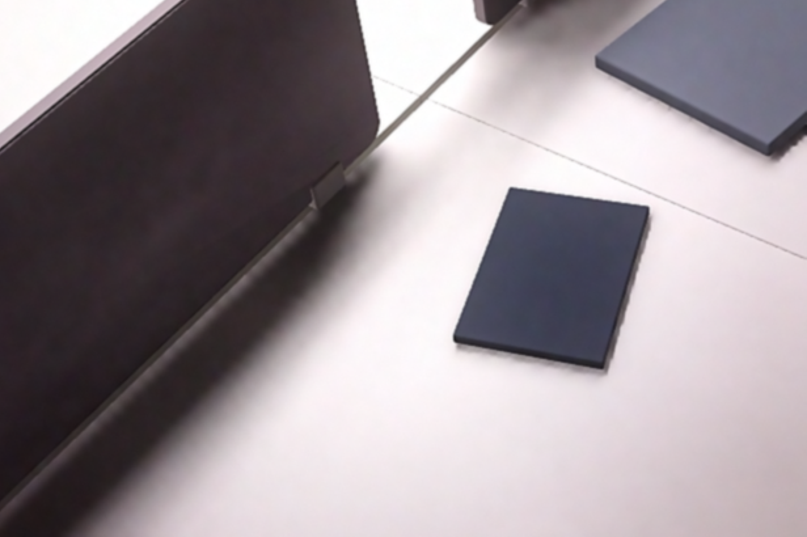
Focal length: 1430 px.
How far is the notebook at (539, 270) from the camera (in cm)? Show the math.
Physical size ≈ 15.2 cm
Opposite edges: (483, 254), (624, 296)
Size in pixels = √((624 - 483)² + (296 - 254)²) = 147 px
Distance = focal length · physical size / size in pixels = 1430 · 15.2 / 147 = 147.9 cm
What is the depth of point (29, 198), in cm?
124.1
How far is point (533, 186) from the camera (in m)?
1.545
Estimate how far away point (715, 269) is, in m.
1.422
